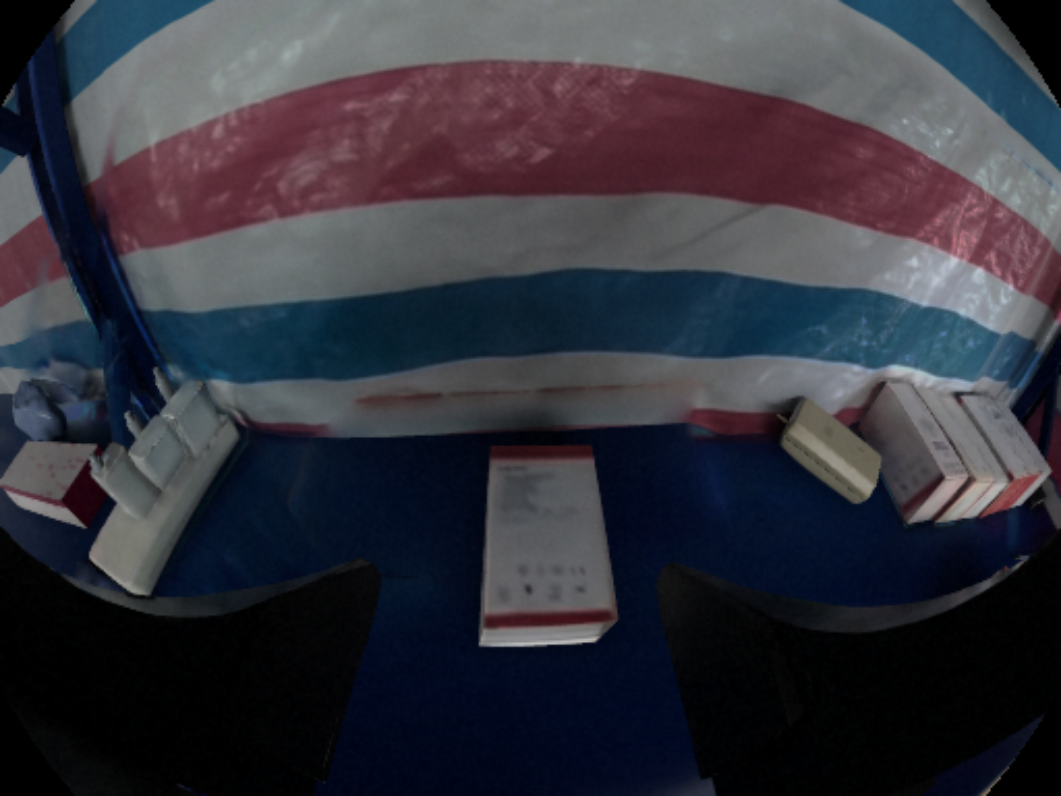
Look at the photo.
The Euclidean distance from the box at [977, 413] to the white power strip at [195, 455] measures 795 millimetres.
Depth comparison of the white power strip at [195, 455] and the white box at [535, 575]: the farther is the white power strip.
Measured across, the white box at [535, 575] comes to 70 millimetres.
